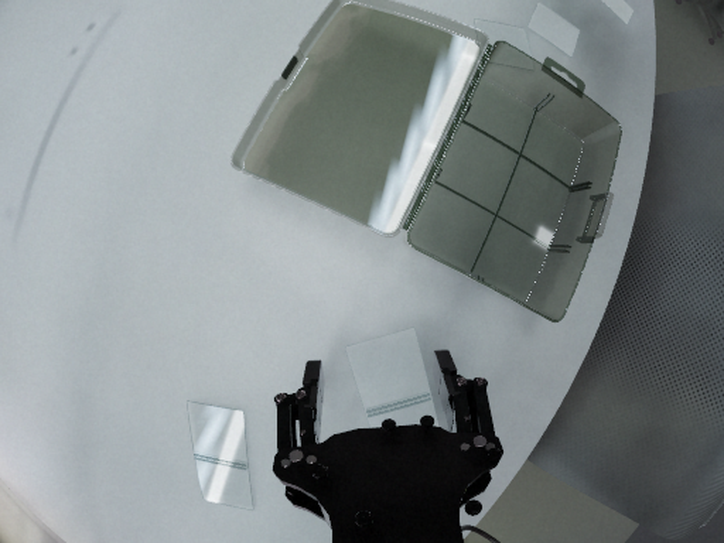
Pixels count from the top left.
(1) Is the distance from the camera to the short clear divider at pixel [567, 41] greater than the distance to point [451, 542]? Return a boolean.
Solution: true
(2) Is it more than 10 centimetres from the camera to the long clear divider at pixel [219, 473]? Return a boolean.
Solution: true
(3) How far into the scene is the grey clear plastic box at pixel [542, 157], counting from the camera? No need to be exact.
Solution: ~22 centimetres
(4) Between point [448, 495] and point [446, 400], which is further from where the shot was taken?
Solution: point [446, 400]
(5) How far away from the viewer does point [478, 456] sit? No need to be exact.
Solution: ~11 centimetres
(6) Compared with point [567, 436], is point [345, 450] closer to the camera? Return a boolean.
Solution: true
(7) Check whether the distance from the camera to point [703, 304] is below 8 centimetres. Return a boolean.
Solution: false
